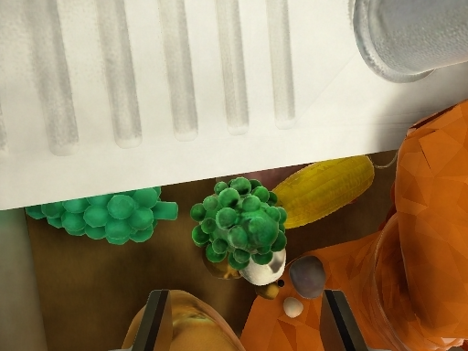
the dark gray ovoid seen at (308, 266) left-right offset from the gripper axis: Right: 1.4 in.
fingertips → the surface at (30, 294): 4.7 in.
the surface at (122, 204) L/R of the gripper: Left.
measured fingertip distance to the surface at (269, 27): 4.1 in.
viewer distance to the dark gray ovoid seen at (308, 266): 7.9 in.
